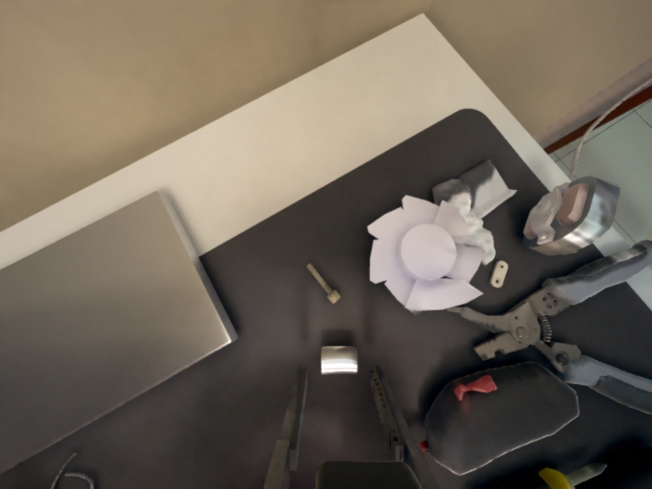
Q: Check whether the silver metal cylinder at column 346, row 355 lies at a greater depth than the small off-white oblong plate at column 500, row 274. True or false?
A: false
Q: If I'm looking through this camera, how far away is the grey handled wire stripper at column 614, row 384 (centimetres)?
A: Maybe 15 cm.
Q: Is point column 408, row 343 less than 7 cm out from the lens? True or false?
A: false
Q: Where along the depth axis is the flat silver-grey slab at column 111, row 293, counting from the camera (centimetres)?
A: Maybe 16 cm.
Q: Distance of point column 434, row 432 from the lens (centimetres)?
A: I'd estimate 14 cm.
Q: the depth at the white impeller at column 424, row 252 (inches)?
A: That's 6 in.
